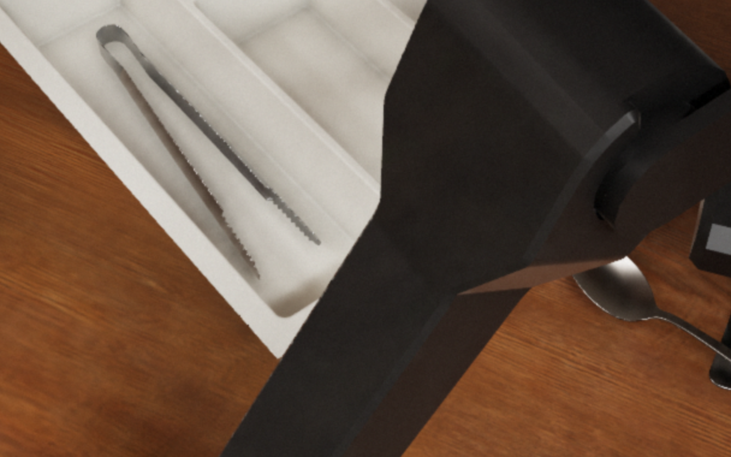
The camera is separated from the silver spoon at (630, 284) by 71.0 cm.
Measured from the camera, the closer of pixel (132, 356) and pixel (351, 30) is pixel (132, 356).
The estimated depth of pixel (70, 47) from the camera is 83.1 cm.
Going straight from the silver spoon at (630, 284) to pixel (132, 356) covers 29.1 cm.
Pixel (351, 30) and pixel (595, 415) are 31.7 cm apart.
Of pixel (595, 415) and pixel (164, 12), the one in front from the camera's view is pixel (595, 415).
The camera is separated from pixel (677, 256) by 72.7 cm.
